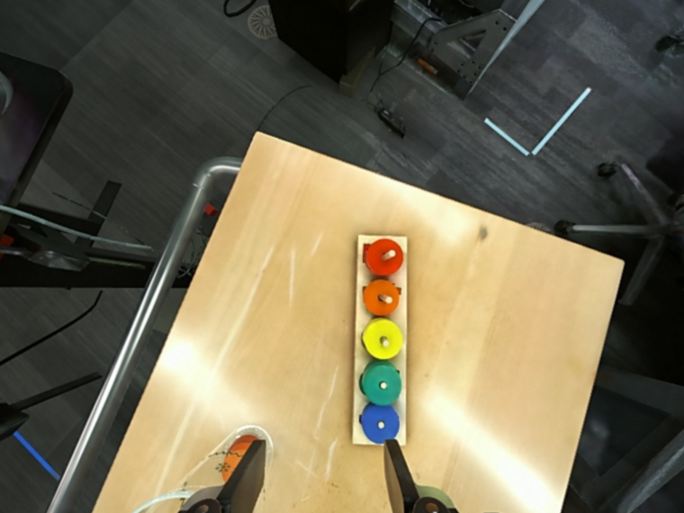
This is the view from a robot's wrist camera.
the green disc @ (384, 373) range from camera - 0.224 m
the yellow disc @ (378, 351) depth estimate - 0.226 m
the red disc @ (378, 267) distance to camera - 0.234 m
